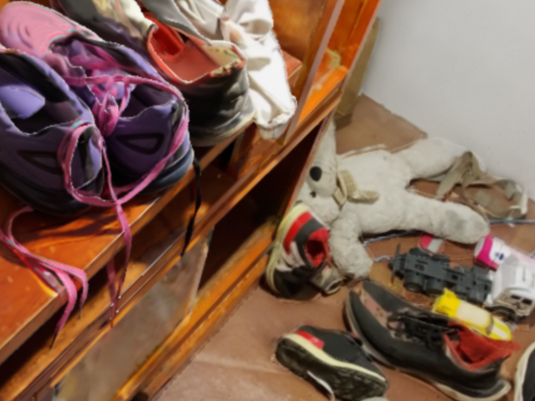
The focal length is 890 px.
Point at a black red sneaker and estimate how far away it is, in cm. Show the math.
Pixel: (372, 314)
Edges: (344, 301), (506, 387)
Span in pixels = sqrt((506 - 344)^2 + (387 - 301)^2) = 183 px
True span ≈ 31.9 cm
Depth = focal length * true span / span in pixels = 890 * 31.9 / 183 = 155.1 cm
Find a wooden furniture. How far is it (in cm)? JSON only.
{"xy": [104, 361], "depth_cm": 117.4}
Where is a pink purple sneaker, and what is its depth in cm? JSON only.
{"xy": [43, 172], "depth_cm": 87.1}
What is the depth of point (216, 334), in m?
1.62
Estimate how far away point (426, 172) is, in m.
1.86
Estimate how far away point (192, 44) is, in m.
1.04
